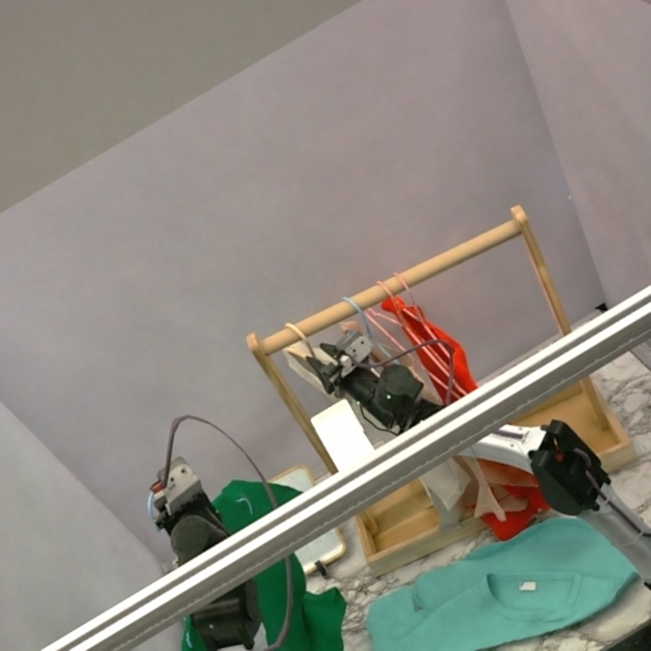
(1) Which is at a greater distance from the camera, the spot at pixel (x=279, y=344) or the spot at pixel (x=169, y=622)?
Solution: spot at pixel (x=279, y=344)
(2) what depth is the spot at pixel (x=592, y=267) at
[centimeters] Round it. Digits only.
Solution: 230
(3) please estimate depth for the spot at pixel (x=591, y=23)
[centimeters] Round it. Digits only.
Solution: 161
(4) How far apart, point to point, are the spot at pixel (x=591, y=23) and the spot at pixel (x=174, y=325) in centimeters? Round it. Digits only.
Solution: 97
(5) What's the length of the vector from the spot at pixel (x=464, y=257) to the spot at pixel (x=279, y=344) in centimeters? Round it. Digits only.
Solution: 36
